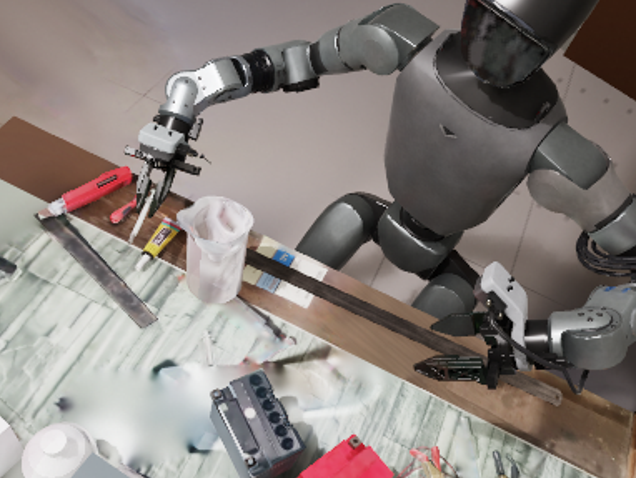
the dark grey battery at x=242, y=422 z distance from camera:
71 cm.
farther from lens, pixel x=225, y=207 or the red-handled clamp at x=430, y=465:
Pixel x=225, y=207.
straight-line distance pixel x=427, y=150 to the dark grey battery at x=242, y=422:
42 cm.
nearer the camera, pixel x=410, y=327 or pixel x=531, y=114:
Pixel x=531, y=114.
pixel x=427, y=150 camera depth:
82 cm.
